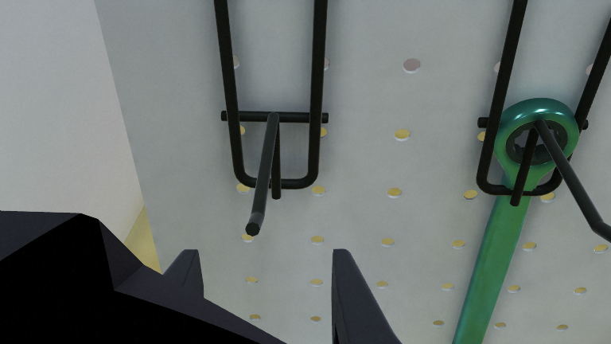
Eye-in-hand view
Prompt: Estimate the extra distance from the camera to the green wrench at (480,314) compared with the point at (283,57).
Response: 75 mm

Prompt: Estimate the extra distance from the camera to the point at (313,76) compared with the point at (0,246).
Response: 166 mm

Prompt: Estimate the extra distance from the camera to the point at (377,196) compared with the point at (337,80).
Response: 33 mm

